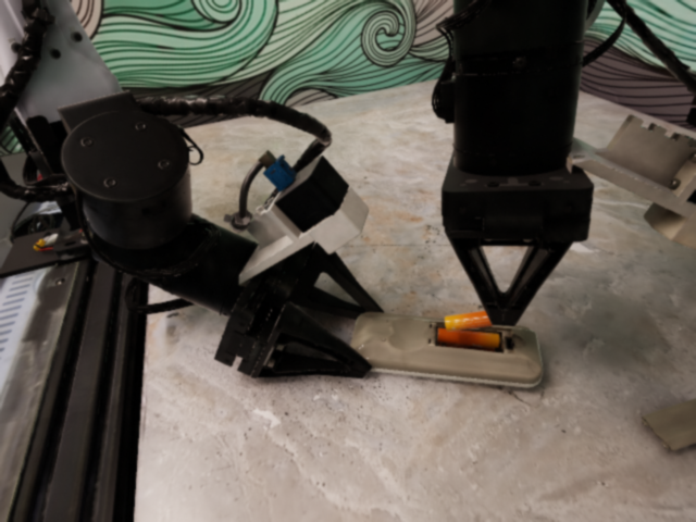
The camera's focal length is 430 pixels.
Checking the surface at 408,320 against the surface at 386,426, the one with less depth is the surface at 386,426.
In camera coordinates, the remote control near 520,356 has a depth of 11in.
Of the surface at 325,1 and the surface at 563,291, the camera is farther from the surface at 325,1.
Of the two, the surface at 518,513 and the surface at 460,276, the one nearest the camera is the surface at 518,513.
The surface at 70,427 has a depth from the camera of 12in.
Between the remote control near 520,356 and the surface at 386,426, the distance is 4in.
